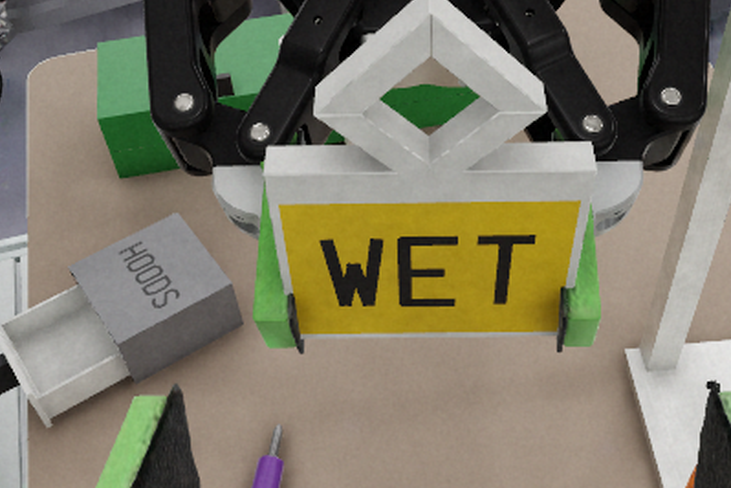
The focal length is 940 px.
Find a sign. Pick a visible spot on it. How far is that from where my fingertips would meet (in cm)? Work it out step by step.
Where the fingertips would meet: pixel (437, 406), depth ≈ 15.8 cm
Sign: pixel (438, 200), depth ≈ 17.9 cm
Forward = object depth − fingertip depth = 17.9 − 15.8 = 2.1 cm
Right of the fingertips ≈ 0.1 cm
Down from the fingertips ≈ -3.6 cm
Distance = √(forward² + right² + down²) = √(2.1² + 0.1² + (-3.6)²) = 4.2 cm
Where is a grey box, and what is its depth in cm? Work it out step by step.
Pixel: (105, 318)
Opposite edges: (71, 264), (127, 375)
Size in the image = √((127 − 71)² + (375 − 264)²) = 124 px
Actual size ≈ 8.9 cm
Distance = focal length × actual size / size in the image = 940 × 8.9 / 124 = 67.5 cm
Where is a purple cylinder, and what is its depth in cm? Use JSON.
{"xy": [275, 468], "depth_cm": 58.8}
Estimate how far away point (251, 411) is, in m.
0.632
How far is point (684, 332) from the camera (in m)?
0.597
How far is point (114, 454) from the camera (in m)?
0.133
